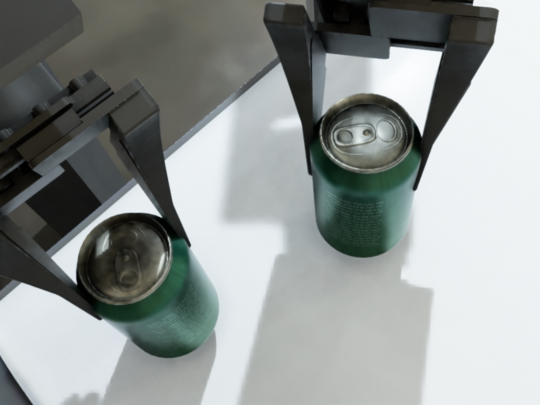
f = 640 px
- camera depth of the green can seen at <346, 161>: 0.362 meters
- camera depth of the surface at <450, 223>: 0.484 meters
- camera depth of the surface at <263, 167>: 0.520 meters
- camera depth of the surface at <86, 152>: 1.267 meters
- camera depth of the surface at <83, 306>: 0.349 meters
